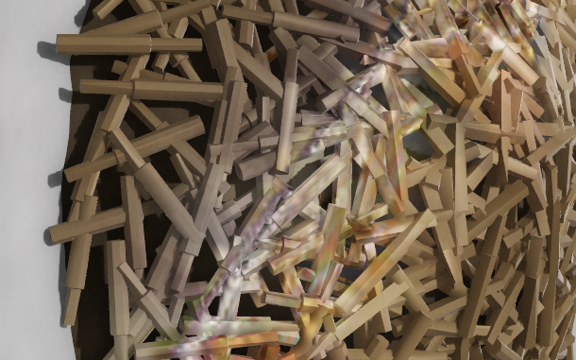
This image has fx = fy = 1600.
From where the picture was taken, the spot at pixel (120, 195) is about 398 mm away.
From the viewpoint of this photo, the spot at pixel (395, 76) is 413 mm away.
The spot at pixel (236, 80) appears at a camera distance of 396 mm.
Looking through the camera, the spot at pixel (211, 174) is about 392 mm away.
